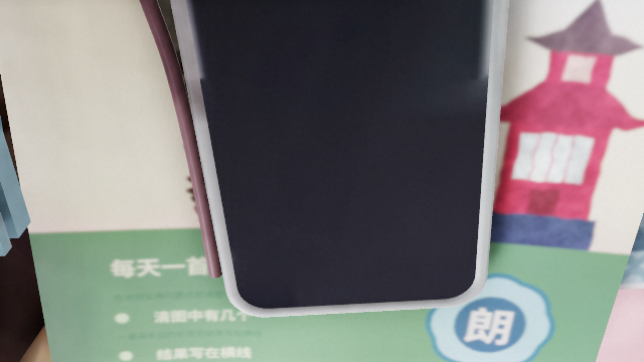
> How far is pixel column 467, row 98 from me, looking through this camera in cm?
18 cm
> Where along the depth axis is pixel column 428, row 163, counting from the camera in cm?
19 cm
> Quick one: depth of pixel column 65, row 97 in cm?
19 cm
